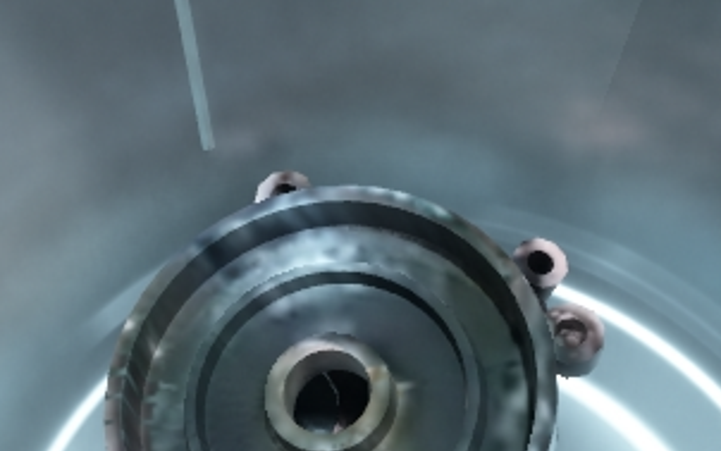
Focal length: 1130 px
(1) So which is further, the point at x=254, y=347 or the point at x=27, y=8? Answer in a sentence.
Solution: The point at x=254, y=347, it's more distant.
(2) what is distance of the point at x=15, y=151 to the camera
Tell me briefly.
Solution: Estimated at 14.0 cm.
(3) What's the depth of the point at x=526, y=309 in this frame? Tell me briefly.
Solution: 14.2 cm from the camera.
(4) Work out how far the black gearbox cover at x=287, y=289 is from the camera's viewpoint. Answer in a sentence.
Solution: I'd say 15.5 cm.
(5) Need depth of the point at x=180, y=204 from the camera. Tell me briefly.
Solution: Somewhere near 16.6 cm.
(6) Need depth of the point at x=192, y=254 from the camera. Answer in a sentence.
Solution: The point at x=192, y=254 sits about 15.3 cm away.
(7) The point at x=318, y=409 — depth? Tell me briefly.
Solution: About 16.6 cm.
